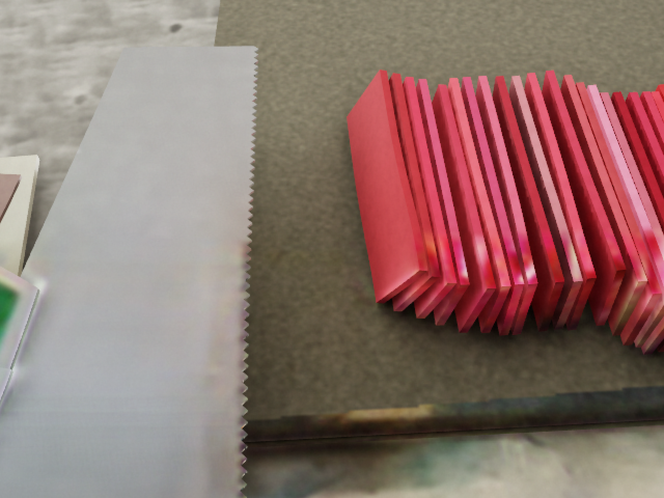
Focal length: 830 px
does the camera sit more than 17 cm from point column 469, row 81
Return JSON. -> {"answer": true}
Check which of point column 258, row 117 and the saw blade at column 129, row 390 is farther from the camera. Return JSON. -> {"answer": "point column 258, row 117"}
Quick one: depth of point column 403, row 161 in centimeters? Return JSON. -> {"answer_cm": 29.9}
What's the distance from my viewpoint to point column 59, row 219 in centimeters? Return JSON. -> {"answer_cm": 27.8}
How far do you reckon point column 59, row 219 is from point column 469, row 81 in centimeters? Return JSON. -> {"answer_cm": 16.0}
Does point column 285, row 167 lie farther from the camera than point column 113, row 453? Return JSON. -> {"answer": true}
